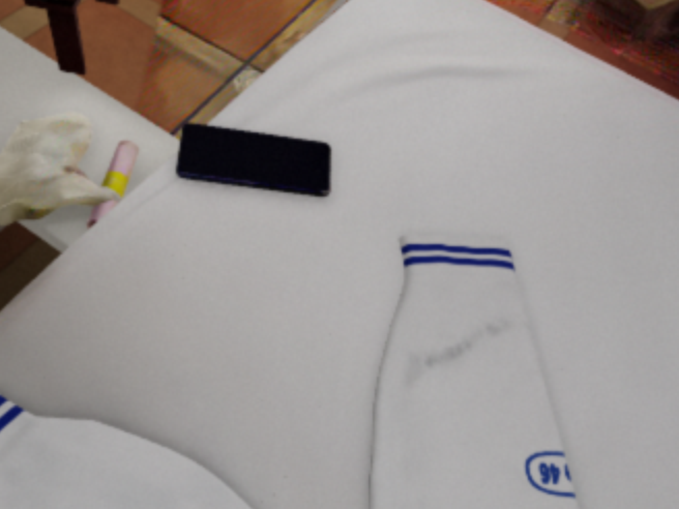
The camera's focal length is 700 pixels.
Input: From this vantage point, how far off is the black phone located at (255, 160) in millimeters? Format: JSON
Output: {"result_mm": 723}
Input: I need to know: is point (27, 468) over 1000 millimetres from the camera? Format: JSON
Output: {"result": false}
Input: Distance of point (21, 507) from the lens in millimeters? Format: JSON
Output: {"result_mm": 461}
